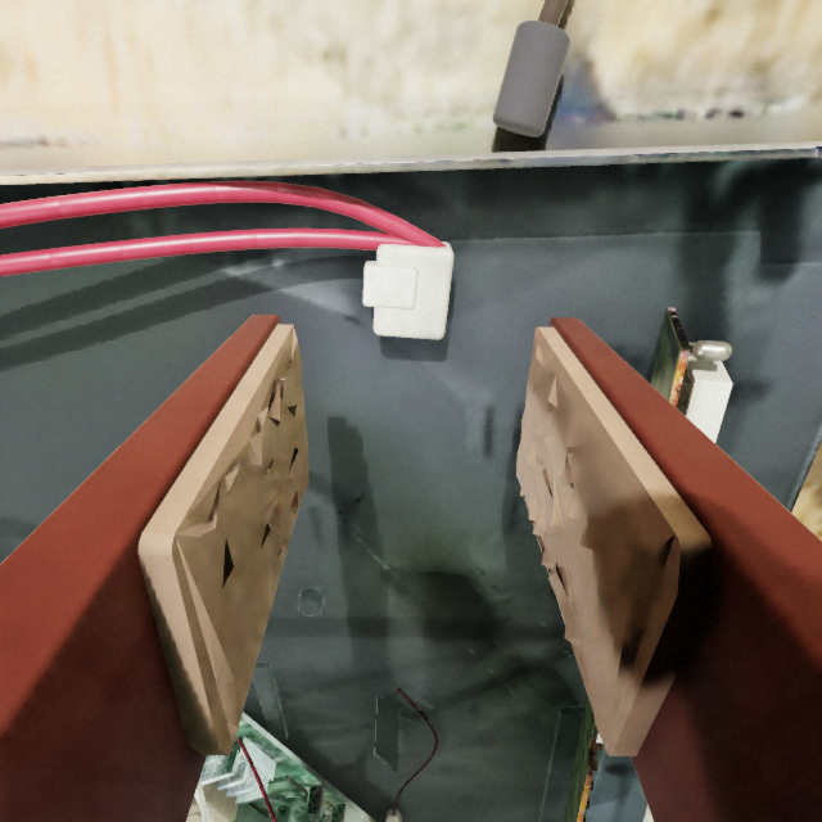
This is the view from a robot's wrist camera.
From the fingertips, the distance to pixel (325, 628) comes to 9.4 centimetres.
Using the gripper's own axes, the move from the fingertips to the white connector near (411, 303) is 0.0 centimetres left, 0.7 centimetres up and 2.3 centimetres forward.
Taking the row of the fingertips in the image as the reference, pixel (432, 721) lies below it.
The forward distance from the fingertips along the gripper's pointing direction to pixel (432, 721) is 3.4 centimetres.
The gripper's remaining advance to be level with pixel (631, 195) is 3.1 centimetres.
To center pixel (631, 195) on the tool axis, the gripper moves 3.7 centimetres right and 2.2 centimetres up.
